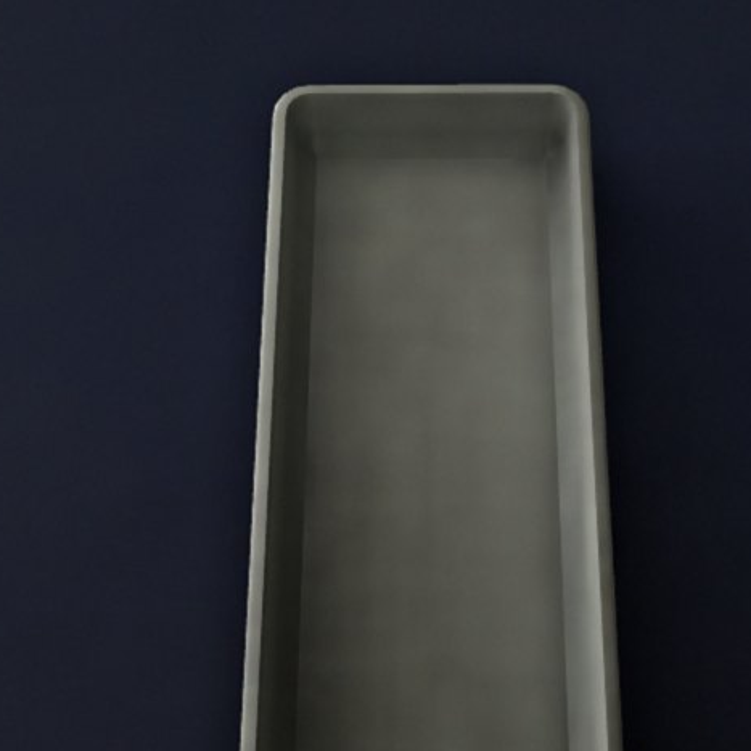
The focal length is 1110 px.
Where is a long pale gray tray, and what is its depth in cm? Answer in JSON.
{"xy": [447, 430], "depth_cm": 15.1}
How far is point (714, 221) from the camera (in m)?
0.163
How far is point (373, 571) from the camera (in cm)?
14.5
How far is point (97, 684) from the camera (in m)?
0.142
